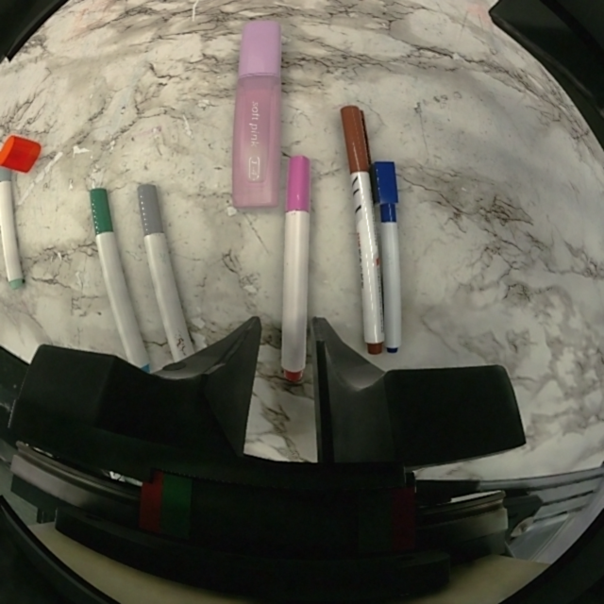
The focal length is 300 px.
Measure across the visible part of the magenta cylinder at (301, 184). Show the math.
Real span ≈ 1.3 cm
Endpoints: (286, 184), (310, 184)
Span in pixels = 310 - 286 = 24 px
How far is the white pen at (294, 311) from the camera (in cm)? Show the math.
Real span ≈ 9.2 cm
Endpoints: (292, 381), (297, 209)
Span in pixels = √((297 - 292)² + (381 - 209)²) = 172 px
Depth = focal length × real span / span in pixels = 300 × 9.2 / 172 = 16.0 cm
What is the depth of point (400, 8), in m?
0.13
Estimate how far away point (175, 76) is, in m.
0.14
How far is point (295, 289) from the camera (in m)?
0.15
